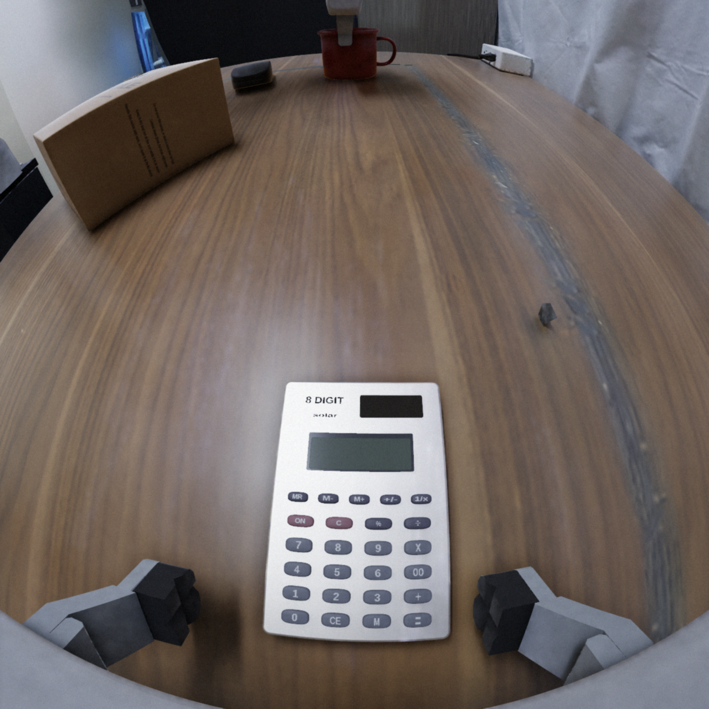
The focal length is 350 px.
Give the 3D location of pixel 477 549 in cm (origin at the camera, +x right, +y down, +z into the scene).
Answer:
(4.0, 6.3, 9.6)

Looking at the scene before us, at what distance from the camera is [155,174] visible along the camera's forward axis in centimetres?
22.8

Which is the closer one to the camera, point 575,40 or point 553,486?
point 553,486

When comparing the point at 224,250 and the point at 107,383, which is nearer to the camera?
the point at 107,383

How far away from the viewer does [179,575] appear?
7.0 centimetres

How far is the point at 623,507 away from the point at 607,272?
0.445ft

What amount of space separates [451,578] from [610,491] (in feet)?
0.231

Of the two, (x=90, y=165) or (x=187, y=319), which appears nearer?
(x=187, y=319)

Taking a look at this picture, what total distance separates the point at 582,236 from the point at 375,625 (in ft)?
0.766

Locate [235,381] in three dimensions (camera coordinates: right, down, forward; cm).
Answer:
(-4.8, 1.1, 13.4)

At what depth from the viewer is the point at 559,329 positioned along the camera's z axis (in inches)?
5.64

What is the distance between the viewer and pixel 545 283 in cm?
16.0

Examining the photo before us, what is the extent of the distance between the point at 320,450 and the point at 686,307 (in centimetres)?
23.6

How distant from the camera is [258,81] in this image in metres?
0.377

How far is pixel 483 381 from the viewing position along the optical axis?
5.14 inches

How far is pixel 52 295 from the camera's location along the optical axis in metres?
0.173

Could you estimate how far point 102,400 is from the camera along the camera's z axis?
0.130m

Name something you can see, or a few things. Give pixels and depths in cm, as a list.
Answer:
- red cup (352, 58): 36.8 cm
- brown cardboard box (147, 120): 19.3 cm
- black glasses case (257, 70): 37.2 cm
- white calculator (360, 463): 10.7 cm
- white power strip box (497, 55): 49.7 cm
